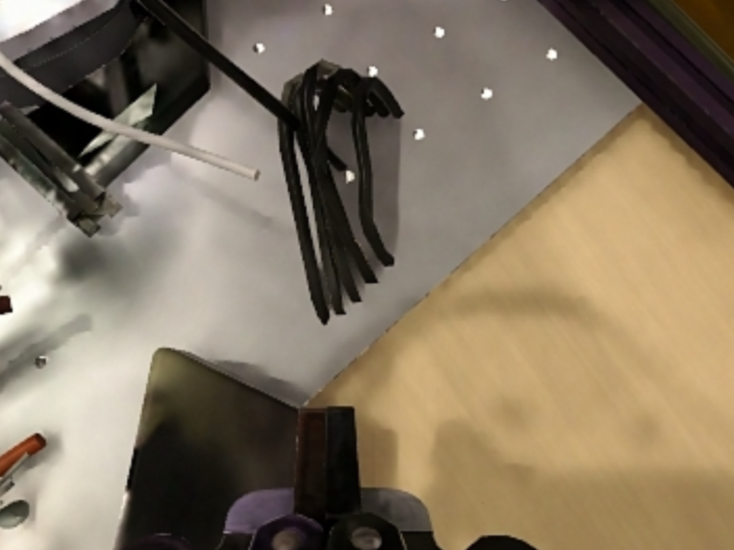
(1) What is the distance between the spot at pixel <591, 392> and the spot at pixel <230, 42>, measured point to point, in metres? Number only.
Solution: 0.240
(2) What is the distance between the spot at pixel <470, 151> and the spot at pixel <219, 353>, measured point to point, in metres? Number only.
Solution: 0.150
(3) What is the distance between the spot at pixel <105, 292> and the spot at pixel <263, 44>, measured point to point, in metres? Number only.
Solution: 0.143
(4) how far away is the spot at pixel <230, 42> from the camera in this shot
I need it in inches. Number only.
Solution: 10.4
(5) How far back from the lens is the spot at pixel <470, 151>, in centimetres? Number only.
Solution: 25.7
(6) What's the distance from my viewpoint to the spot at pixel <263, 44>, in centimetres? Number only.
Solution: 26.4
